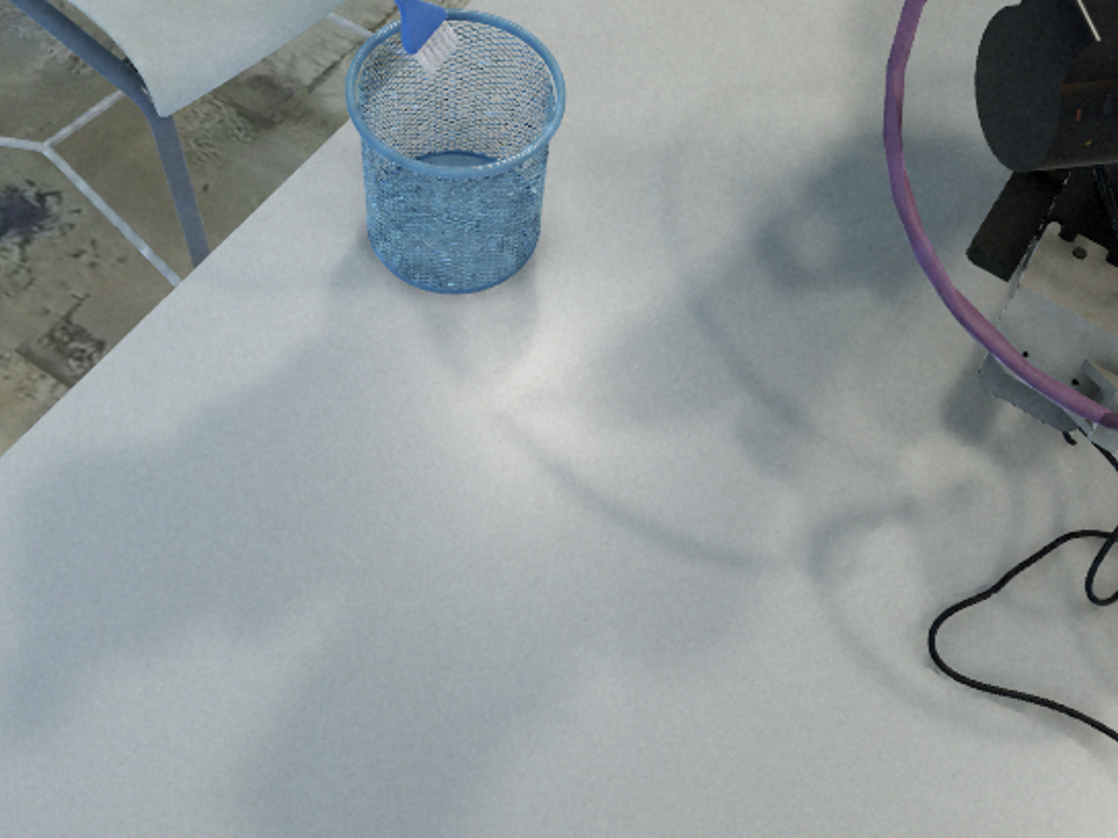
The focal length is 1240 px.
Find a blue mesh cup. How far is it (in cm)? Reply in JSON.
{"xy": [414, 259], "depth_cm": 56.4}
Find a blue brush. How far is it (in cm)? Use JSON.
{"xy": [428, 54], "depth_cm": 49.7}
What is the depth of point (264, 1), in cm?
110.1
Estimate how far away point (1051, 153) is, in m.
0.403
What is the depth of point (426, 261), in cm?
53.8
